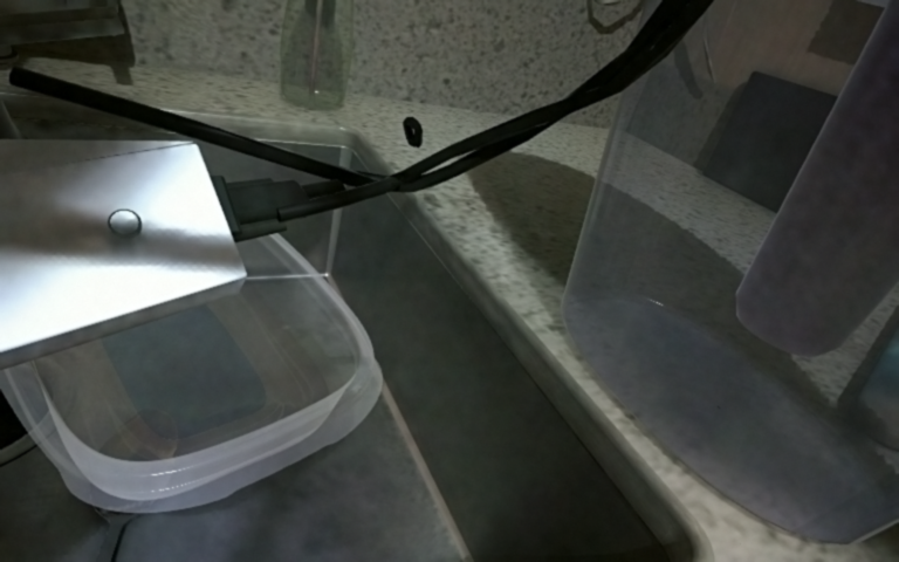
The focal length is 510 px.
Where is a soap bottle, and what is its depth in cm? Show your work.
Pixel: (313, 60)
Edge pixels: (279, 52), (352, 55)
Size in the image = √((352 - 279)² + (55 - 52)²) = 73 px
True size ≈ 6.1 cm
Distance = focal length · true size / size in the image = 510 · 6.1 / 73 = 42.6 cm
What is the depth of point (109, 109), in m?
0.15
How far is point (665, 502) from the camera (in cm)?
18.0
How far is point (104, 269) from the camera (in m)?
0.11
